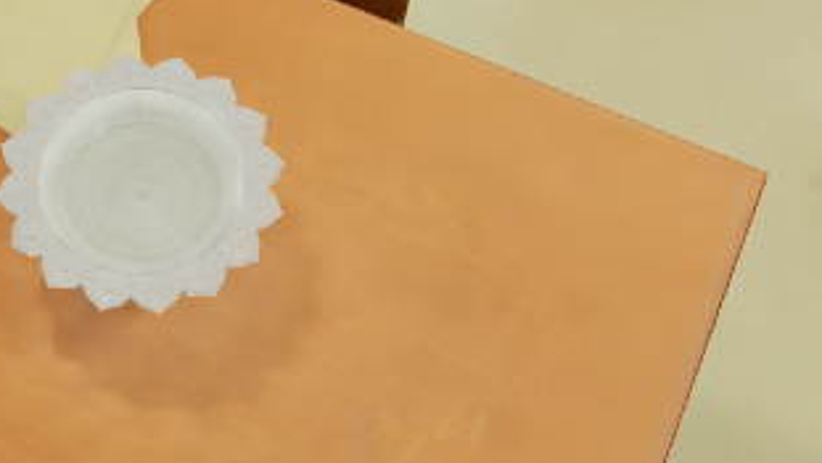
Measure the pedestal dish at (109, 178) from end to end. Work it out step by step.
Real size ≈ 28.8 cm
Opposite edges: (13, 171), (277, 196)
Apparent size = √((277 − 13)² + (196 − 171)²) = 265 px
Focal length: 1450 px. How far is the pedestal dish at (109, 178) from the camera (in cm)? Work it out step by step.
Depth = focal length × real size ÷ apparent size = 1450 × 28.8 ÷ 265 = 157.6 cm
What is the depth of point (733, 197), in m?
1.804
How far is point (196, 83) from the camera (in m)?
1.634
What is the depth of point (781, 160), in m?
2.683
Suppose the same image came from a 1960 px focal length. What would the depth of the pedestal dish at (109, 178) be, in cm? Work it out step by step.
Depth = focal length × real size ÷ apparent size = 1960 × 28.8 ÷ 265 = 213.0 cm
